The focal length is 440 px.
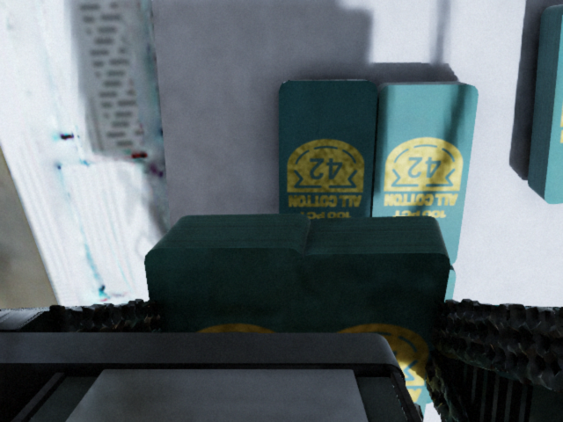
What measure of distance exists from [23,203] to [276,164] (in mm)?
129

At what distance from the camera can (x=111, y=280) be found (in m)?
0.24

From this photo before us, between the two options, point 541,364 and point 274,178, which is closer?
point 541,364

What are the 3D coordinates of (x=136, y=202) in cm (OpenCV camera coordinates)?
(-7.2, -0.4, 22.0)

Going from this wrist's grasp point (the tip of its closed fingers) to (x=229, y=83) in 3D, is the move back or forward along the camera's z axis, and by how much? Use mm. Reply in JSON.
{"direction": "forward", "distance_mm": 57}

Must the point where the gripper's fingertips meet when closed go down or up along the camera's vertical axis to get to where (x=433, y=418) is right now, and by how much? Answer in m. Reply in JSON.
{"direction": "down", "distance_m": 0.090}

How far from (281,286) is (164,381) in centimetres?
6.6

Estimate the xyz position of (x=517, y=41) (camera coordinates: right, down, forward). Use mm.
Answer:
(102, -73, 190)

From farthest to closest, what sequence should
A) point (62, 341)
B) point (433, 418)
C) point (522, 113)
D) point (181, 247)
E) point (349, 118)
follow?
point (433, 418), point (522, 113), point (349, 118), point (181, 247), point (62, 341)

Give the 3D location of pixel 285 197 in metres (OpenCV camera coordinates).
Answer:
(0.002, -0.006, 0.188)

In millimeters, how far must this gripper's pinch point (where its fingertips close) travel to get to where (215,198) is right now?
95

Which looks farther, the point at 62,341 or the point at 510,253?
the point at 510,253

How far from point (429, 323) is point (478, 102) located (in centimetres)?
12.3

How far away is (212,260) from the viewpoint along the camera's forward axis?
0.11m

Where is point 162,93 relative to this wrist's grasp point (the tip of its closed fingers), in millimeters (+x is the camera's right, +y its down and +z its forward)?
(-59, -88, 58)

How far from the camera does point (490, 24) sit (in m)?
0.19

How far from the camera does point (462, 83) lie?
7.02 inches

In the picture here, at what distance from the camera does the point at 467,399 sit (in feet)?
0.36

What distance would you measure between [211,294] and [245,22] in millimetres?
125

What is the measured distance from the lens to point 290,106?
0.580ft

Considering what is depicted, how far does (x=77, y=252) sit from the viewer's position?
0.756ft

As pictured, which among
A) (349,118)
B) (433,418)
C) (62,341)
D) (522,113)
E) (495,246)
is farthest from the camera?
(433,418)

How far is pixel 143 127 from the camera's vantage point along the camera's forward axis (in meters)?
0.21

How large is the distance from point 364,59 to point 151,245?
0.456ft

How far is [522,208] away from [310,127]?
119mm

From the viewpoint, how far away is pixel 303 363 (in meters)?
0.05

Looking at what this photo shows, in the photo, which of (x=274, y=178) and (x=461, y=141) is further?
(x=274, y=178)
